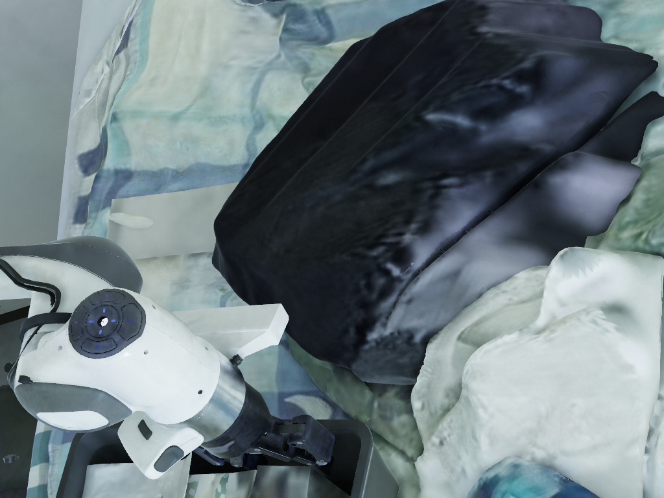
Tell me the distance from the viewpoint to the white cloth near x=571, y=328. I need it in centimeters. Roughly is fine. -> Roughly 194 cm.
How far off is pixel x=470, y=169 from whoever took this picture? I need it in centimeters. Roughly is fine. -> Roughly 208 cm.
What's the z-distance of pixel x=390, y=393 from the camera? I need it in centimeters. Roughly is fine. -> Roughly 208 cm.
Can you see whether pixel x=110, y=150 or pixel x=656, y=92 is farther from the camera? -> Pixel x=110, y=150.
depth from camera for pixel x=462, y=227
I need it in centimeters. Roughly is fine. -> Roughly 206 cm.
